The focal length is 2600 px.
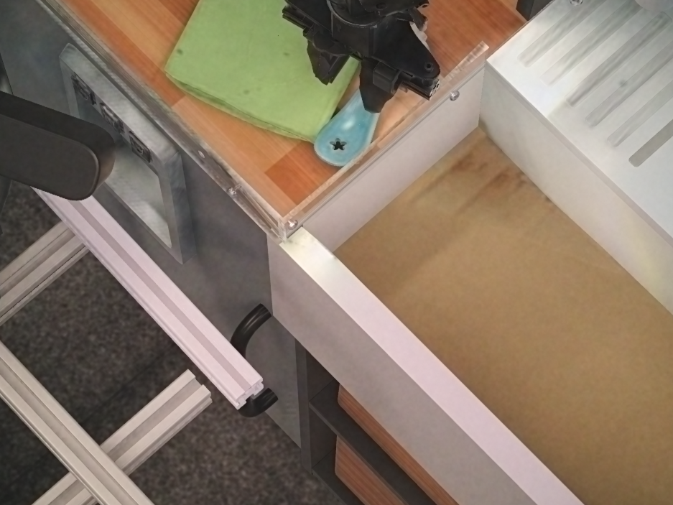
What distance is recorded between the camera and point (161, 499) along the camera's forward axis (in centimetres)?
197.7

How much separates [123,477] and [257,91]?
0.798 ft

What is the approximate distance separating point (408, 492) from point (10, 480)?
355 millimetres

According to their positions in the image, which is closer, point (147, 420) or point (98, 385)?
point (147, 420)

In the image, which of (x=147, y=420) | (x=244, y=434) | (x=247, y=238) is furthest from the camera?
(x=244, y=434)

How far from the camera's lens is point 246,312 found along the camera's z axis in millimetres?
1790

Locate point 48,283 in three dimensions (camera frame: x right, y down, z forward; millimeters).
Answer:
(-168, 18, 1520)

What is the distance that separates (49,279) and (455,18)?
284mm

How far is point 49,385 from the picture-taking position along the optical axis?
2011mm

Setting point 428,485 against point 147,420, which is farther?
point 428,485

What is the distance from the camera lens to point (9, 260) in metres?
2.049

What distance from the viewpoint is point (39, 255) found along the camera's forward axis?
4.971ft

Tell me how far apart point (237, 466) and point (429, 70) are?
64.1 cm

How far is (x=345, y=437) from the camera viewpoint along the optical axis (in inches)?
71.05

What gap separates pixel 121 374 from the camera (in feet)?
6.608

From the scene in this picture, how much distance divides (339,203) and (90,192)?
1.520ft

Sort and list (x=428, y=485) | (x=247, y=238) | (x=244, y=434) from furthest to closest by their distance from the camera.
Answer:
(x=244, y=434), (x=428, y=485), (x=247, y=238)

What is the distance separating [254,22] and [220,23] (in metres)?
0.020

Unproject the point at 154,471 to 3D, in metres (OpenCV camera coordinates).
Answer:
(-0.139, 0.167, 1.986)

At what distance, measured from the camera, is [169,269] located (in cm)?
189.2

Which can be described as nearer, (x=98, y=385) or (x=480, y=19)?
(x=480, y=19)

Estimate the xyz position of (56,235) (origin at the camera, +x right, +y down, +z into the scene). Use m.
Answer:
(-0.163, -0.010, 1.514)

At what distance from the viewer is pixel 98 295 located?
2038 mm
